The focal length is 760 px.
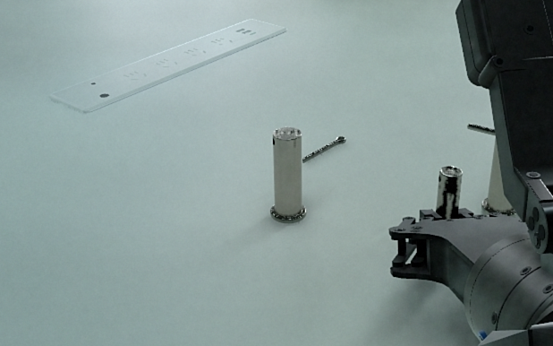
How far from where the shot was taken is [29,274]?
487 mm

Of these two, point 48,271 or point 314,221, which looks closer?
point 48,271

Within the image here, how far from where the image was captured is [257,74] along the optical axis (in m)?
0.772

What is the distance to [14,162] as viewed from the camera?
2.029ft

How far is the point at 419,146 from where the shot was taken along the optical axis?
629 mm

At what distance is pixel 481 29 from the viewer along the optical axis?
1.025 feet

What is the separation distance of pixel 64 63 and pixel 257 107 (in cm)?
24.0

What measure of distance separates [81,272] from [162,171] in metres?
0.134

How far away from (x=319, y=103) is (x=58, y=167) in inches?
9.57

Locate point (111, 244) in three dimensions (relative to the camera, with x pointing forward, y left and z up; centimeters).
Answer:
(51.5, 11.1, -4.8)

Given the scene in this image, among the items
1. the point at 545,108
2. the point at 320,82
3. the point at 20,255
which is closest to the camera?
the point at 545,108

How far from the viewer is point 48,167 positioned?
0.611m

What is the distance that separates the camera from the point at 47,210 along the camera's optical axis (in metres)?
0.554

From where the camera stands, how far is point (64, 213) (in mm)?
549

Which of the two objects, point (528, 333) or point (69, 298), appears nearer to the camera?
point (528, 333)

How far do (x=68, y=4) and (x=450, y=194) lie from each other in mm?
697

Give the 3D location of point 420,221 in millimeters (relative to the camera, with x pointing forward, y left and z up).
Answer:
(440, -83, -28)
